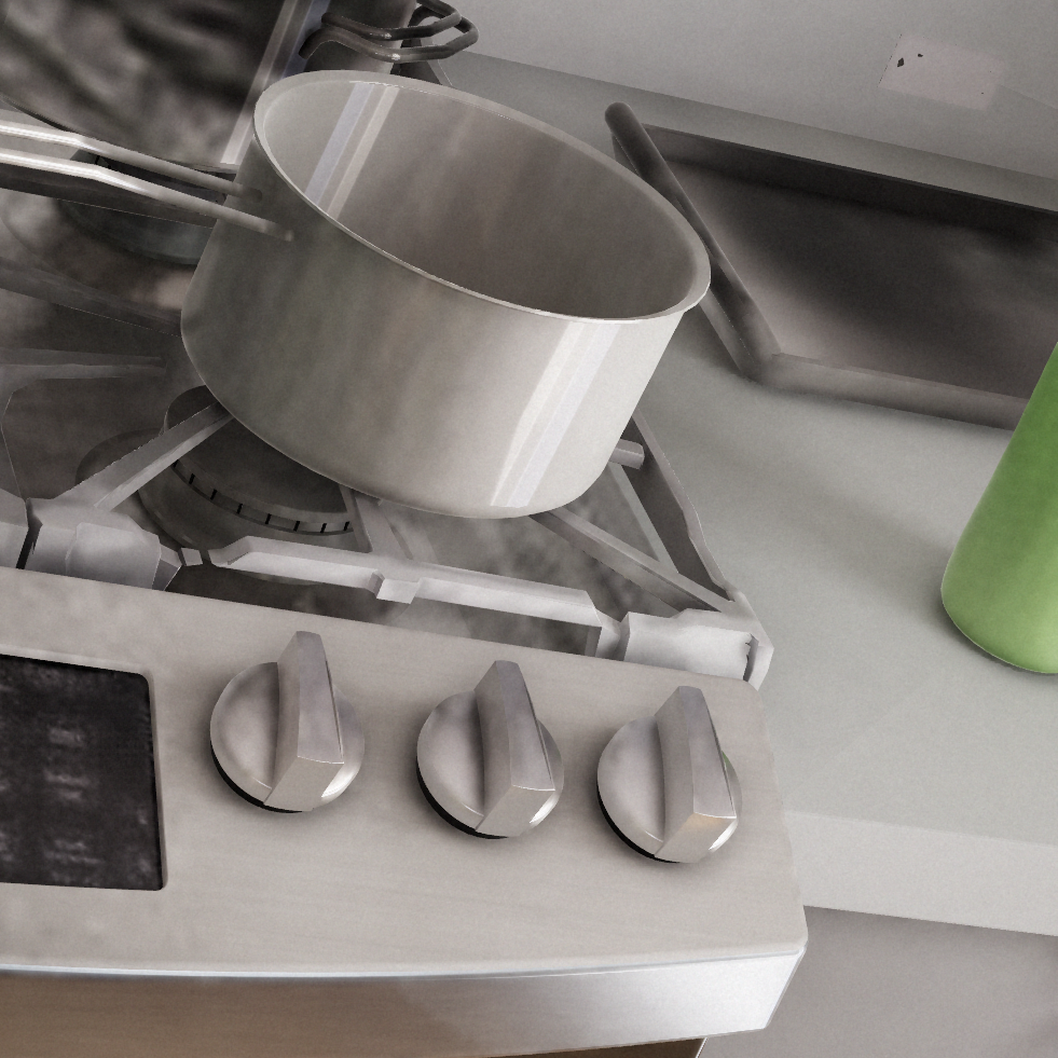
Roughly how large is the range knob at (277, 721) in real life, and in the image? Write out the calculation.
Actual span: about 5.2 cm
Edges: (252, 666), (317, 806)
Span in the image = sqrt((317 - 252)^2 + (806 - 666)^2) = 154 px
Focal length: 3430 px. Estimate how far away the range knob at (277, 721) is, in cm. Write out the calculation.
Distance = focal length * actual span / span in the image = 3430 * 5.2 / 154 = 115.8 cm
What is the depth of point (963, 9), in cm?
178.4
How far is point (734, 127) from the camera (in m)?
1.76
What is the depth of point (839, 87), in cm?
179.4
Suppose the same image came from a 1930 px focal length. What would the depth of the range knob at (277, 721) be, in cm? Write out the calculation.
Distance = focal length * actual span / span in the image = 1930 * 5.2 / 154 = 65.2 cm
